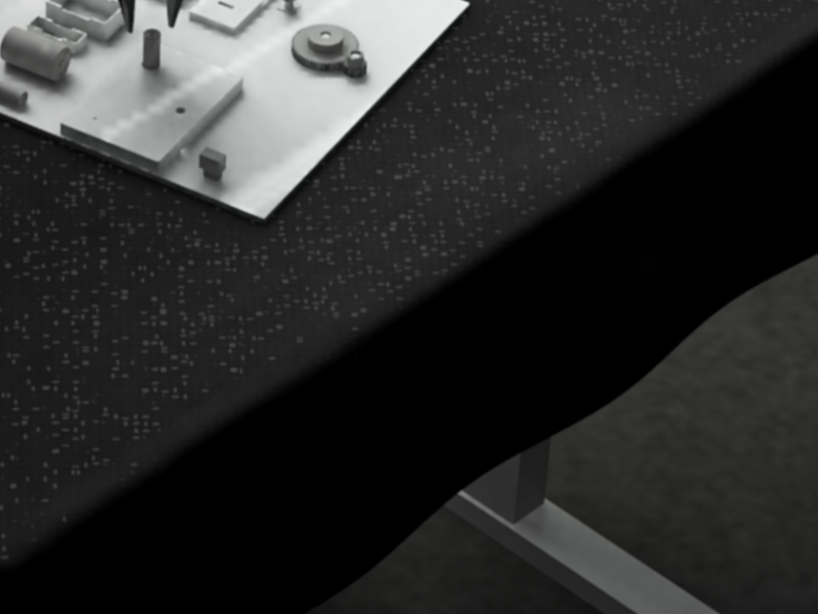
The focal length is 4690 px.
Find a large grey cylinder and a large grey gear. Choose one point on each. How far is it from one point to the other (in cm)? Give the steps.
Large grey cylinder: at (28, 47), depth ≈ 429.7 cm
Large grey gear: at (339, 42), depth ≈ 435.3 cm
Gap in the image plane ≈ 28.3 cm
Depth gap = 435.3 - 429.7 = 5.6 cm
Straight-line distance = √(gap in the image plane² + depth gap²) = √(28.3² + 5.6²) = 28.8 cm
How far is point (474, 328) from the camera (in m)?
4.20
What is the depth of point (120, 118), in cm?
425.0
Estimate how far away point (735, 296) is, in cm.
456.4
